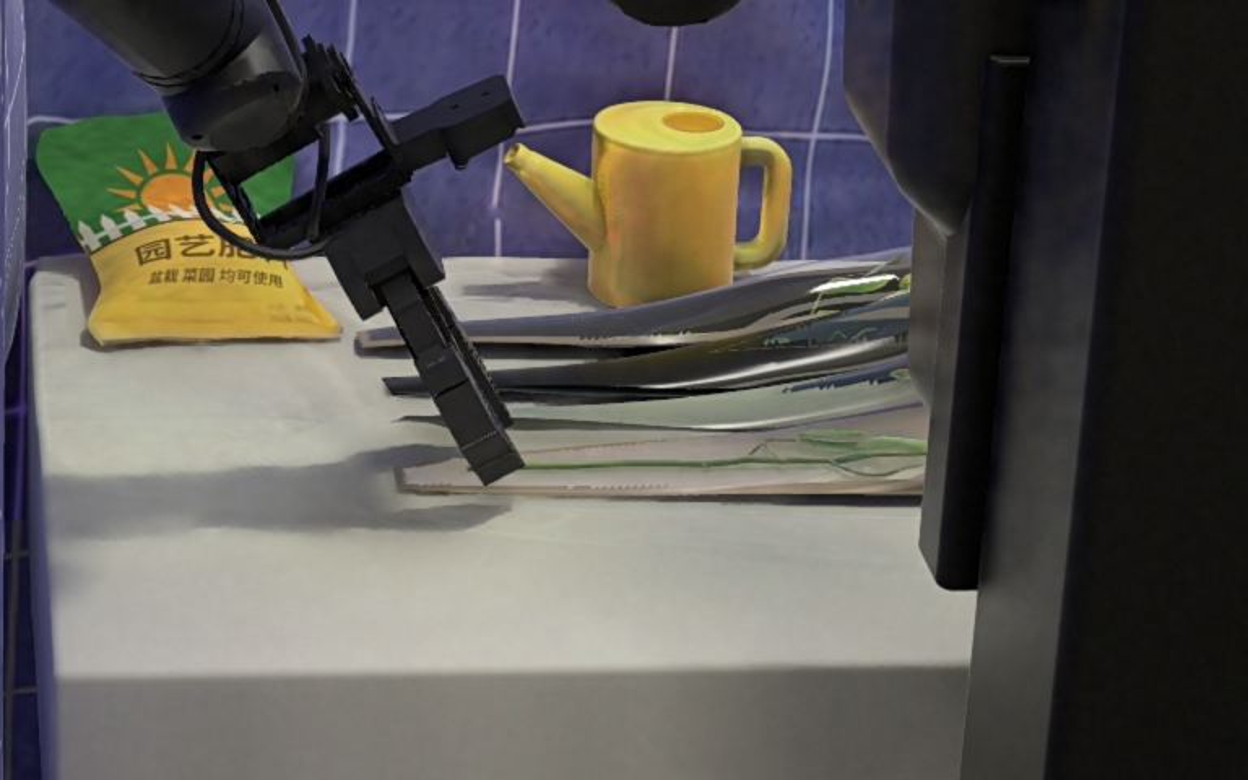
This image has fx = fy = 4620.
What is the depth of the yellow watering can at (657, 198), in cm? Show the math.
True size ≈ 15.0 cm
Endpoints: (572, 233), (783, 149)
Size in the image = √((783 - 572)² + (233 - 149)²) = 227 px
Distance from the camera = focal length · true size / size in the image = 4620 · 15.0 / 227 = 305.3 cm
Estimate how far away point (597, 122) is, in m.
3.013
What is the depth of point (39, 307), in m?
2.971
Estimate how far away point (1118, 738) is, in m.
2.237
